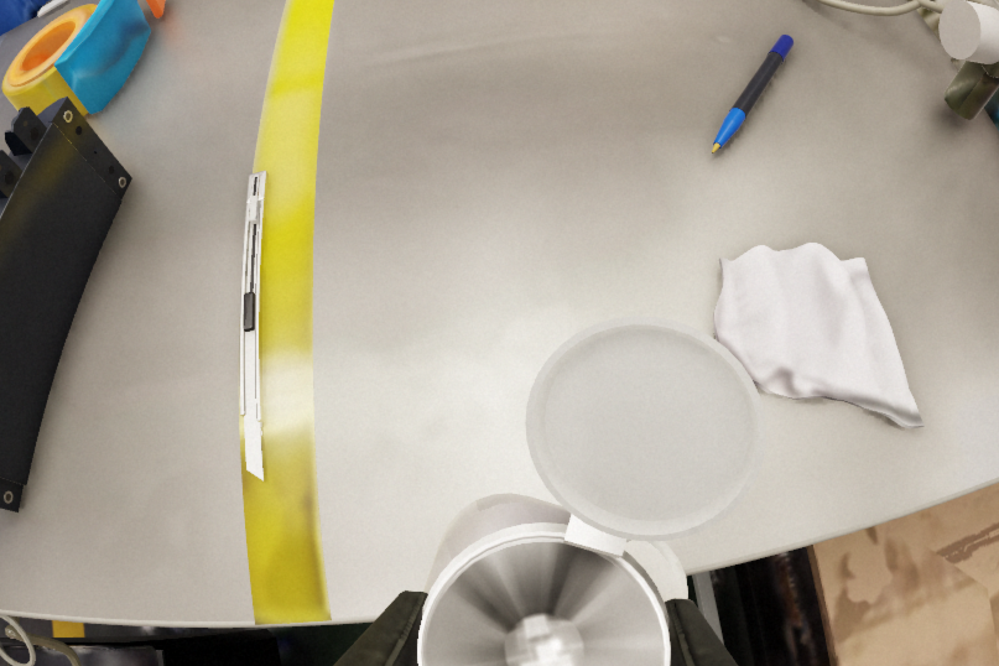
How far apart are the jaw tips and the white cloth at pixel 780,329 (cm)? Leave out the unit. 19.9
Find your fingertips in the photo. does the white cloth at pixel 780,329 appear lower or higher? higher
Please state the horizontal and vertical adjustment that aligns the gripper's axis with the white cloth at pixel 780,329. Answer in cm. 10.0 to the right, 2.0 down
